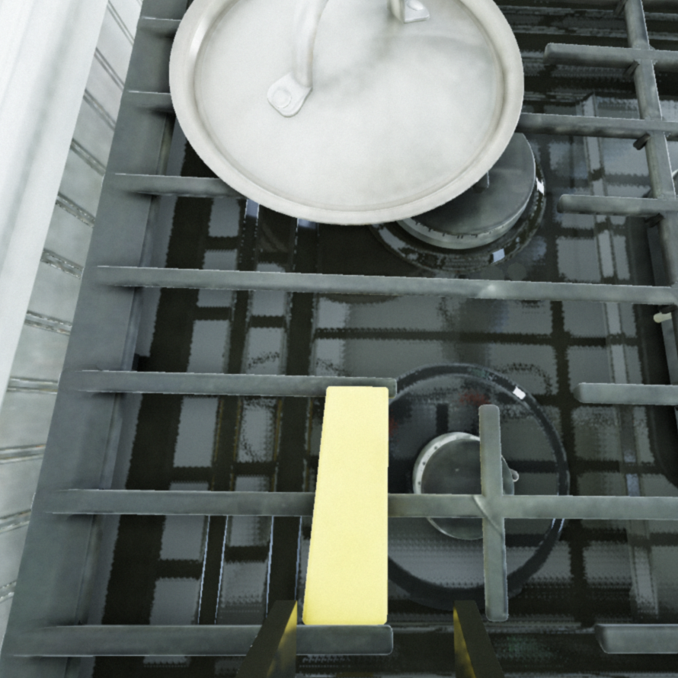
> The yellow block width? Tell me briefly.
Maybe 1.0 inches.
> How far do you reckon the pot lid seen at x=365, y=55 is from the stove grate seen at x=115, y=295? Answer in a sentence.
That's roughly 6.8 inches.
> How far into the scene is the pot lid, counting from the camera? Tell me briefly.
Maybe 7.0 inches.
